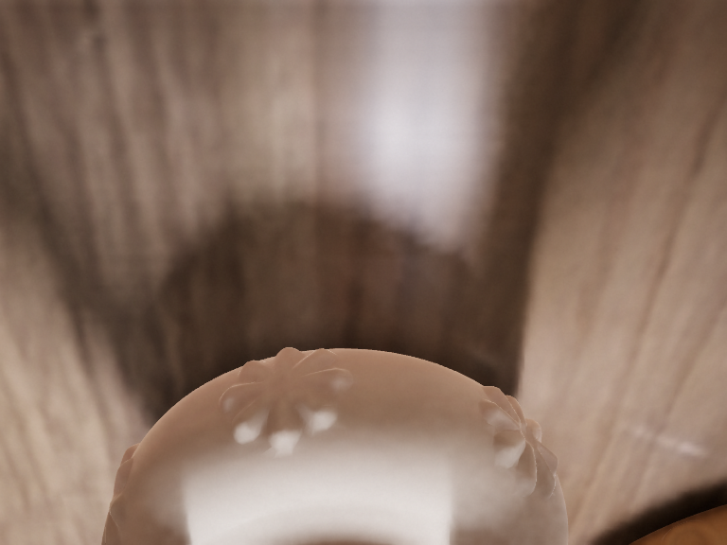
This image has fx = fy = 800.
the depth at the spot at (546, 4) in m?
Approx. 0.075 m.
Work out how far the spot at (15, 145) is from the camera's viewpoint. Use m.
Approx. 0.082 m.
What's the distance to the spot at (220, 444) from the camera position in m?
Approx. 0.075 m.
